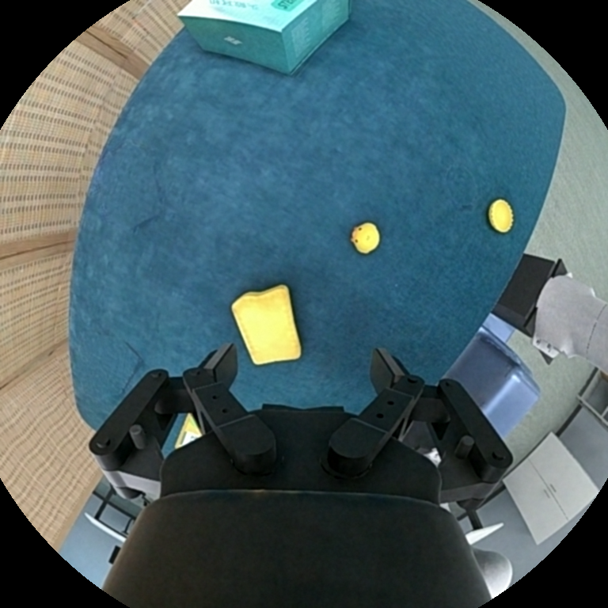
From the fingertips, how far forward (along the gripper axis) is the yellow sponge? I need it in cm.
15 centimetres

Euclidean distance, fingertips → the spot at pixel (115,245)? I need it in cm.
36 centimetres

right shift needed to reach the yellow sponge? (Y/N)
N

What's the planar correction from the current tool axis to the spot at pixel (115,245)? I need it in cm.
31 centimetres to the left, 9 centimetres up

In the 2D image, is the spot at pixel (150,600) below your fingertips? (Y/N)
Y

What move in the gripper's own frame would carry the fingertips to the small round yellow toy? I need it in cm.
7 centimetres to the right, 8 centimetres up, 14 centimetres forward

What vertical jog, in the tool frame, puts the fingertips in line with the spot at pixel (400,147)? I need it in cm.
21 centimetres up

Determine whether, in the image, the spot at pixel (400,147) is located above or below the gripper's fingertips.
above

